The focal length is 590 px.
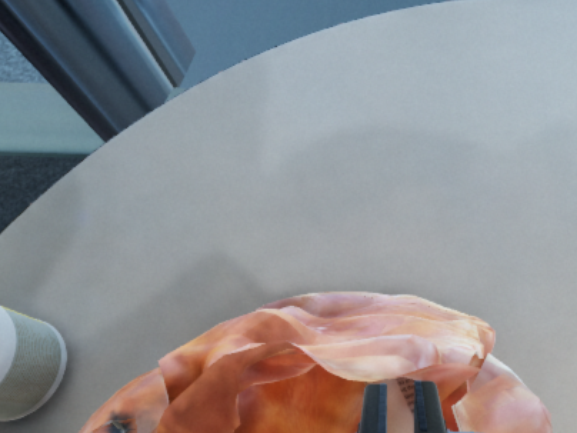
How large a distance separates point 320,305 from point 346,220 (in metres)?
0.074

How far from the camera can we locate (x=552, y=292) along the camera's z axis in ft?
1.133

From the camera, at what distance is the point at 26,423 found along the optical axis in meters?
0.365

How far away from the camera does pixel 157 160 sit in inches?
16.31

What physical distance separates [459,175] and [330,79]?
0.117 metres

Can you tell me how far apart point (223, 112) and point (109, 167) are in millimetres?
83

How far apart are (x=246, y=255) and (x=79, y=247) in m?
0.104

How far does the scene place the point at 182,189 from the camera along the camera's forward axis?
0.404 m

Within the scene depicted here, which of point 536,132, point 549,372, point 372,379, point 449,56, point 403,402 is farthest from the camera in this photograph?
point 449,56

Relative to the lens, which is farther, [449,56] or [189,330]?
[449,56]

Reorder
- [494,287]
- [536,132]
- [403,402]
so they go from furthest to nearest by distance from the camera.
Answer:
[536,132], [494,287], [403,402]

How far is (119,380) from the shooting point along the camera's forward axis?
0.366 meters

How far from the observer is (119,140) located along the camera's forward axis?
0.424m

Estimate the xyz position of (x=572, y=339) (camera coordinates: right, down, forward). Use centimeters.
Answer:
(16.8, 7.4, 33.4)

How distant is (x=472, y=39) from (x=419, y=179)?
12.4 centimetres

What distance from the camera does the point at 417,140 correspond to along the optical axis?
0.394m

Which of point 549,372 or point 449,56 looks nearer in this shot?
point 549,372

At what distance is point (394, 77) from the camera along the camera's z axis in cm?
41.4

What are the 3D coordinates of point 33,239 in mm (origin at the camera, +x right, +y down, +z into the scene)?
(-156, 12, 405)

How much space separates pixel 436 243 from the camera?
36.7cm

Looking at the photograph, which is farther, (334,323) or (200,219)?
(200,219)

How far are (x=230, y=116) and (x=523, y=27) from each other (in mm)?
228

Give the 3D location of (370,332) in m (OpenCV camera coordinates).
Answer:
(0.040, 0.056, 0.288)
